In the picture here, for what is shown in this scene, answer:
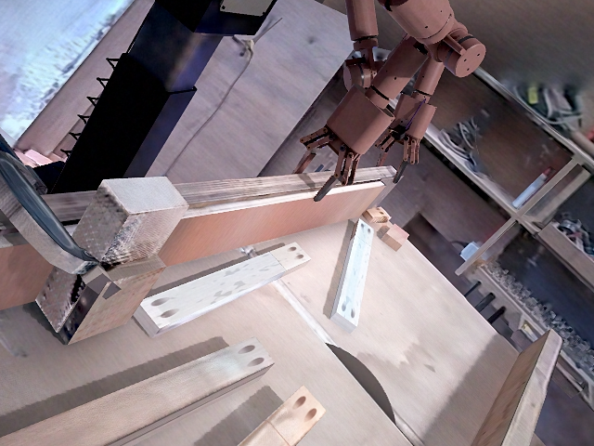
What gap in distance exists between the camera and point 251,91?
88.69 inches

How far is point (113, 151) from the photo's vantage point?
1252 millimetres

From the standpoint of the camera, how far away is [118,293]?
0.563 meters

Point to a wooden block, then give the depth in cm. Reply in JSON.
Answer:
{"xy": [137, 236], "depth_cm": 53.8}

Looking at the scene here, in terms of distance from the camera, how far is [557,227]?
1910 mm

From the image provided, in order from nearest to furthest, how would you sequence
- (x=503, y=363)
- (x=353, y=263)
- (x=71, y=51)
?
1. (x=353, y=263)
2. (x=503, y=363)
3. (x=71, y=51)

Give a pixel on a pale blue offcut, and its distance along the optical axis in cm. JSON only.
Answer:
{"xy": [368, 231], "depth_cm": 121.3}

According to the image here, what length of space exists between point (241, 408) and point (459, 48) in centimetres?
56.1

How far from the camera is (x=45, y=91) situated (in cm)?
219.5

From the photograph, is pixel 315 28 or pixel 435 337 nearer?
pixel 435 337

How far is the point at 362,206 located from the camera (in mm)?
1258

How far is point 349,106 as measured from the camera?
35.58 inches

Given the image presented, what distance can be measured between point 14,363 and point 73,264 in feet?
0.401

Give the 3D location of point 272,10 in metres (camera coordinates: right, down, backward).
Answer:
(-0.101, -0.870, -2.250)

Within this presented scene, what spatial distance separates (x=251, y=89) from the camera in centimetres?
225.3

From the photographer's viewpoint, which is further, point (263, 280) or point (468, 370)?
point (468, 370)

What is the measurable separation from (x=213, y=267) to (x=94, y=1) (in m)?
1.811

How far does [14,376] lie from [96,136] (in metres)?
0.838

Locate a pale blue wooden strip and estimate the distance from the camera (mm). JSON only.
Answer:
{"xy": [358, 256], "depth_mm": 1092}

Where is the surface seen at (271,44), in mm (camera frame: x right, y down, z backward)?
(-105, -733, -2248)
